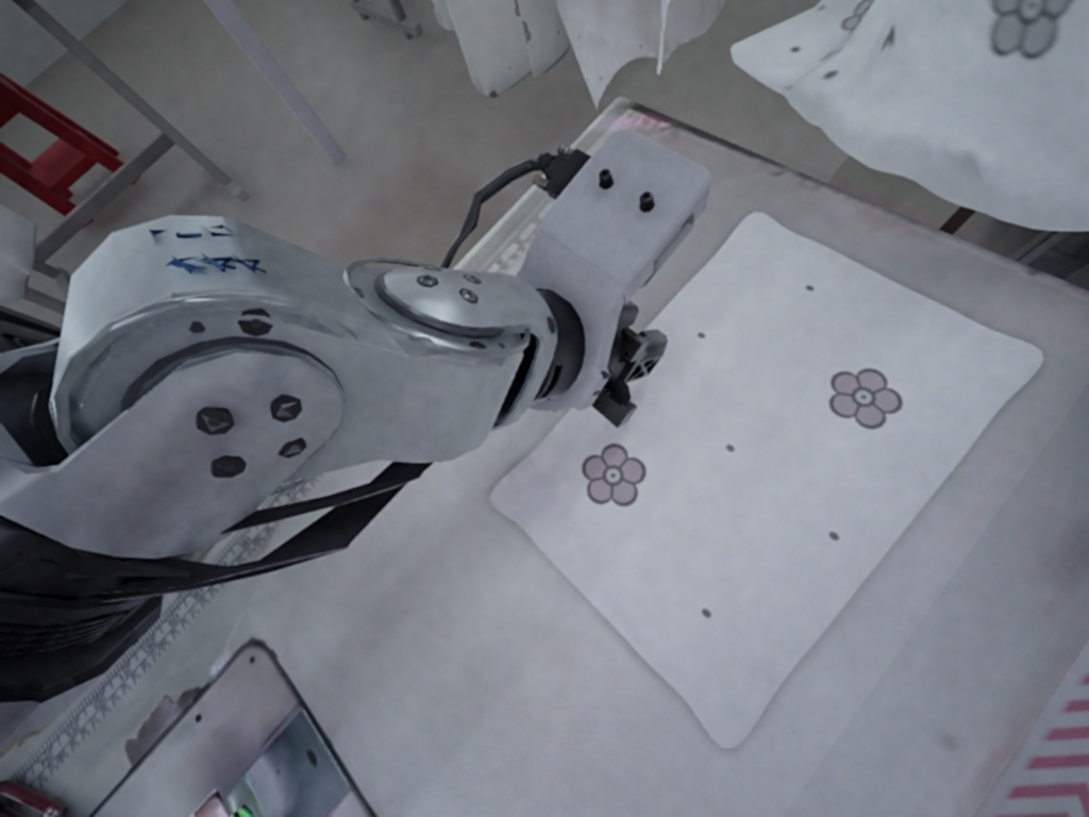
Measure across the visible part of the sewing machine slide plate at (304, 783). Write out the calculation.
Physical span ≈ 5.6 cm
Edges: (256, 797), (328, 754)
Span in pixels = √((328 − 256)² + (797 − 754)²) = 84 px
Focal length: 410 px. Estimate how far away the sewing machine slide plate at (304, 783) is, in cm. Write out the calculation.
Distance from the camera = focal length × physical span ÷ span in pixels = 410 × 5.6 ÷ 84 = 27.3 cm
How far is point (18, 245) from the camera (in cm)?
112.3
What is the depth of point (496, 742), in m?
0.25
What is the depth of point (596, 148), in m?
0.38
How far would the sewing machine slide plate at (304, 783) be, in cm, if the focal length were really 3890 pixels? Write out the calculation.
Distance from the camera = focal length × physical span ÷ span in pixels = 3890 × 5.6 ÷ 84 = 259.3 cm
